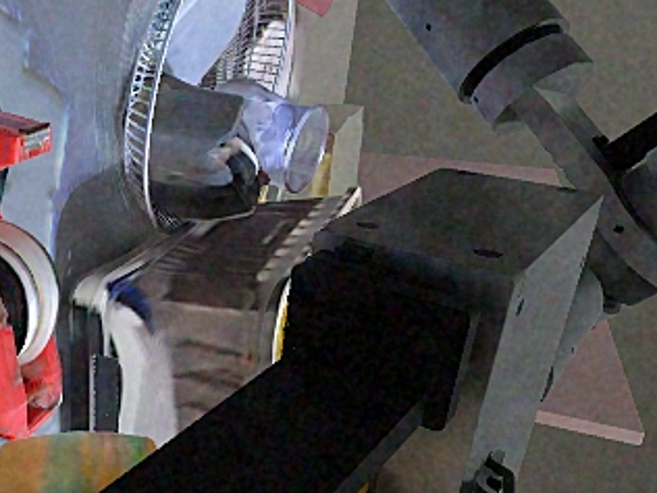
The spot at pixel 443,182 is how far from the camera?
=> 224 millimetres
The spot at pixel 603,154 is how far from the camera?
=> 358 millimetres
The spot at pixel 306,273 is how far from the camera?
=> 158 millimetres
